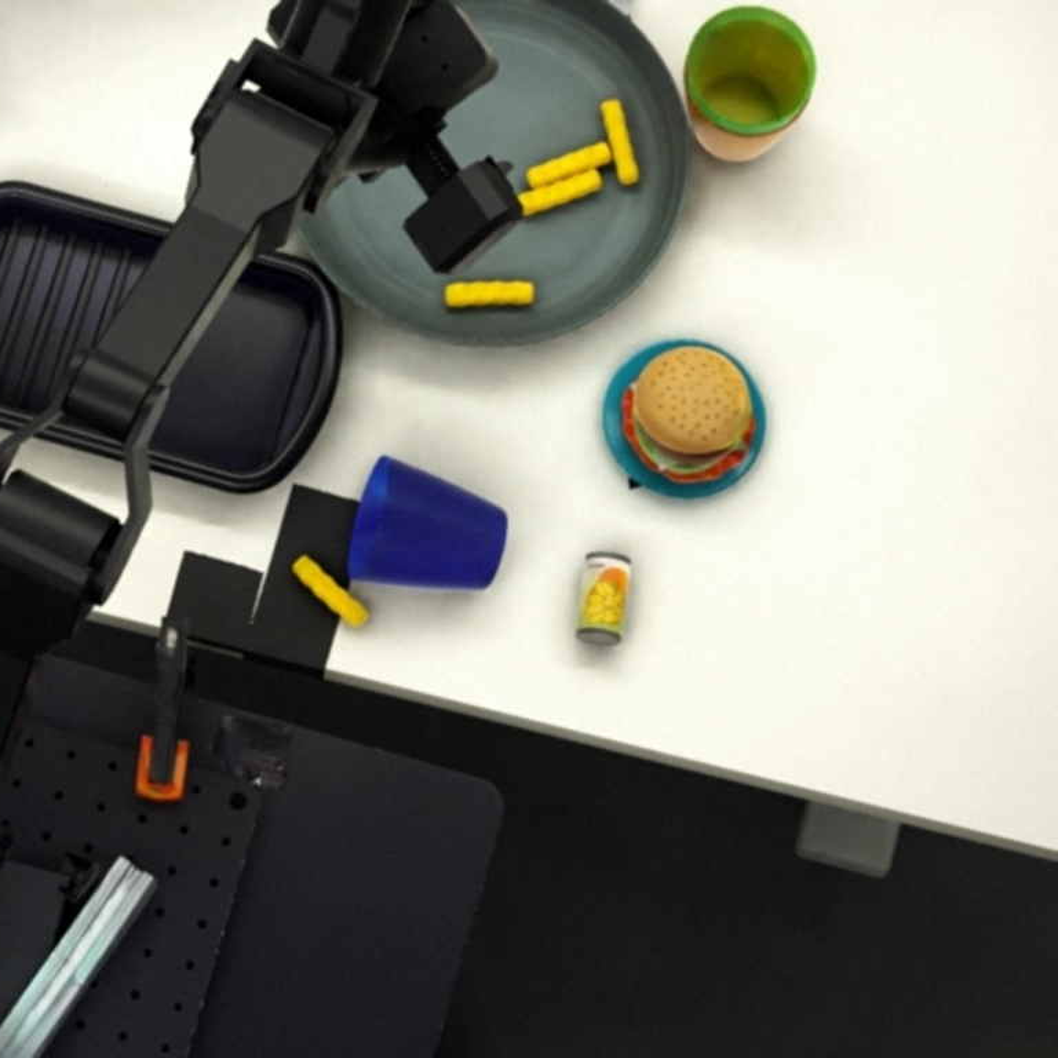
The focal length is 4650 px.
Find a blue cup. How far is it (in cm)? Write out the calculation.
Pixel: (418, 540)
Opposite edges: (416, 587), (443, 479)
Size in pixels = sqrt((443 - 416)^2 + (587 - 479)^2) = 111 px
Real size: about 6.6 cm
Depth = focal length * real size / size in pixels = 4650 * 6.6 / 111 = 276.5 cm
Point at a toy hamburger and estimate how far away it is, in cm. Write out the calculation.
Pixel: (692, 409)
Opposite edges: (652, 361), (728, 469)
Size in pixels = sqrt((728 - 652)^2 + (469 - 361)^2) = 132 px
Real size: about 8.4 cm
Depth = focal length * real size / size in pixels = 4650 * 8.4 / 132 = 295.9 cm
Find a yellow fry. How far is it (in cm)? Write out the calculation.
Pixel: (609, 117)
Opposite edges: (609, 100), (630, 182)
Size in pixels = sqrt((630 - 609)^2 + (182 - 100)^2) = 85 px
Real size: about 5.4 cm
Depth = focal length * real size / size in pixels = 4650 * 5.4 / 85 = 295.4 cm
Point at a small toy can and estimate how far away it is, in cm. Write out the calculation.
Pixel: (606, 626)
Opposite edges: (597, 644), (609, 552)
Size in pixels = sqrt((609 - 597)^2 + (644 - 552)^2) = 93 px
Real size: about 5.5 cm
Depth = focal length * real size / size in pixels = 4650 * 5.5 / 93 = 275.0 cm
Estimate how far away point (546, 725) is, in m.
2.773
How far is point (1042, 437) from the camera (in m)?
2.825
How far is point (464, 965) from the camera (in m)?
3.477
